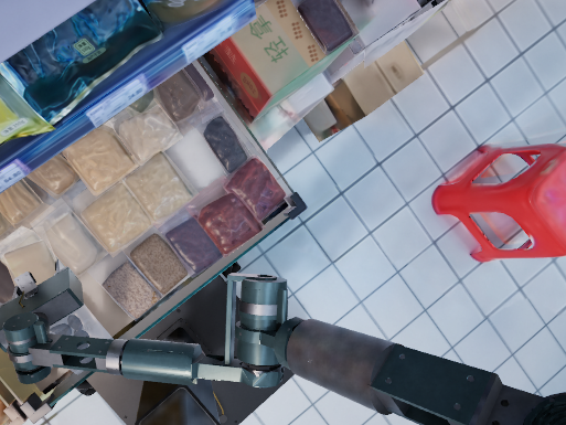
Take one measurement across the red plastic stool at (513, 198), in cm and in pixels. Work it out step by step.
Actual size ~ 43.9 cm
Edge pixels: (513, 145), (515, 258)
Size in the image = sqrt((515 - 513)**2 + (258 - 145)**2) = 113 px
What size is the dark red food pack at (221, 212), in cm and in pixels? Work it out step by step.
Actual size ~ 14.8 cm
Edge pixels: (203, 189), (245, 242)
Size in the image = sqrt((245 - 203)**2 + (242 - 189)**2) = 68 px
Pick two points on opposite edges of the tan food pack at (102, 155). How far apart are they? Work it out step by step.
Actual size ~ 11.0 cm
Edge pixels: (78, 173), (122, 142)
Size in the image = sqrt((122 - 78)**2 + (173 - 142)**2) = 54 px
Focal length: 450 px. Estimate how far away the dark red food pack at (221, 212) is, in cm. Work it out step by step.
Depth = focal length * actual size / size in the image = 450 * 14.8 / 68 = 97.9 cm
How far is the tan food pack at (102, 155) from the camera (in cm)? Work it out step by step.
Depth = focal length * actual size / size in the image = 450 * 11.0 / 54 = 91.7 cm
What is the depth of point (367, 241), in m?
1.885
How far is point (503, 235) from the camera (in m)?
1.979
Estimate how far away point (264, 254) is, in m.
1.819
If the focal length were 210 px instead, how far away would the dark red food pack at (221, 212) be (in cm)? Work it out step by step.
Depth = focal length * actual size / size in the image = 210 * 14.8 / 68 = 45.7 cm
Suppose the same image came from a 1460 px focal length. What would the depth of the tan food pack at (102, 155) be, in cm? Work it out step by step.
Depth = focal length * actual size / size in the image = 1460 * 11.0 / 54 = 297.4 cm
